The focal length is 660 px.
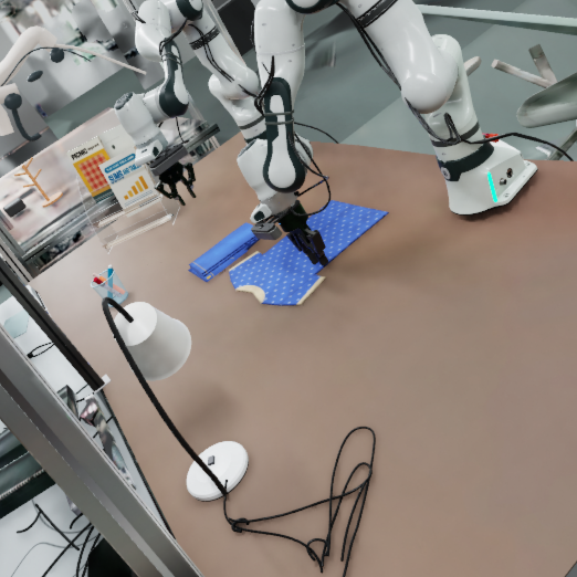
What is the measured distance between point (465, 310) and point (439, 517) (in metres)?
0.478

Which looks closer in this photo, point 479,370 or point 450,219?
point 479,370

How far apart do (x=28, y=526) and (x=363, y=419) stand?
2.640 feet

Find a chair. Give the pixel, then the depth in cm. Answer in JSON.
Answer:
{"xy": [560, 104], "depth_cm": 245.2}

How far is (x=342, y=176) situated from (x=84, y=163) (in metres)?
1.069

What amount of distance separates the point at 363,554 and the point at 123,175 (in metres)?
1.908

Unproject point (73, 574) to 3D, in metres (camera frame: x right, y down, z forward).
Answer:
(-0.417, 0.554, 1.284)

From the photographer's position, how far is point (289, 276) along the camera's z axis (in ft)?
5.905

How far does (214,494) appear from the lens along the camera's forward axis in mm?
1255

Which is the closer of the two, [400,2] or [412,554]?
[412,554]

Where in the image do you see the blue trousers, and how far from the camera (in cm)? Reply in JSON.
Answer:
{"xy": [228, 253], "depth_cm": 206.9}

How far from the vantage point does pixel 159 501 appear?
4.373 feet

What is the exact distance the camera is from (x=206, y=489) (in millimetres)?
1268

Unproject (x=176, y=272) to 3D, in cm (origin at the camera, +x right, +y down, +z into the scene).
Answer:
(-37.2, -5.4, 218.8)

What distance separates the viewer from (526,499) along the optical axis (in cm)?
97.6

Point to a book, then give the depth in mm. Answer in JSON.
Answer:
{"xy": [86, 169], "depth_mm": 2593}

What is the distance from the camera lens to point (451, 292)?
4.693 feet

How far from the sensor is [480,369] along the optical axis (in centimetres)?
121.6

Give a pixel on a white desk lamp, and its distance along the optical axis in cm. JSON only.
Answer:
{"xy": [159, 337], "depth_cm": 118.9}

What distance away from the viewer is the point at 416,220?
1733 millimetres

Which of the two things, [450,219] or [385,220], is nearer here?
[450,219]
